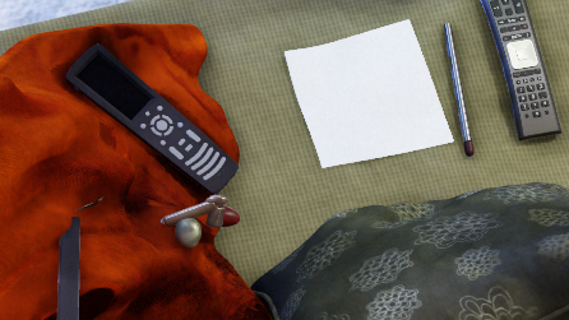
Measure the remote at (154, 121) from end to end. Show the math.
Actual span ~ 23.1 cm
Opposite edges: (78, 58), (228, 183)
Apparent span = sqrt((228 - 78)**2 + (183 - 58)**2) = 195 px
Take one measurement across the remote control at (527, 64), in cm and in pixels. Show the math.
Actual span ~ 5.1 cm
Opposite edges: (503, 71), (543, 61)
Apparent span = sqrt((543 - 503)**2 + (71 - 61)**2) = 41 px
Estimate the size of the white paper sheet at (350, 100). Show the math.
Actual span ~ 16.6 cm
Opposite edges: (302, 113), (432, 80)
Apparent span = sqrt((432 - 302)**2 + (113 - 80)**2) = 134 px
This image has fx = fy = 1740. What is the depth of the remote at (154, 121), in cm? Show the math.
Depth = focal length * actual span / apparent span = 1740 * 23.1 / 195 = 206.1 cm
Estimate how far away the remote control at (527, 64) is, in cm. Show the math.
Depth = focal length * actual span / apparent span = 1740 * 5.1 / 41 = 216.4 cm
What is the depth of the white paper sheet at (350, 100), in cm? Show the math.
Depth = focal length * actual span / apparent span = 1740 * 16.6 / 134 = 215.6 cm
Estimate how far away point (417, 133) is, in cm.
209.7
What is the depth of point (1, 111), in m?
1.910
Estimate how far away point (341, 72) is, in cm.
211.5
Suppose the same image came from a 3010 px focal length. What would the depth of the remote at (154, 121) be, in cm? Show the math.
Depth = focal length * actual span / apparent span = 3010 * 23.1 / 195 = 356.6 cm
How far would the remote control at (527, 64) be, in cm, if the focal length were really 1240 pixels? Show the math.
Depth = focal length * actual span / apparent span = 1240 * 5.1 / 41 = 154.2 cm
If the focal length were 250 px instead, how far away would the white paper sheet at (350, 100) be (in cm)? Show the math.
Depth = focal length * actual span / apparent span = 250 * 16.6 / 134 = 31.0 cm
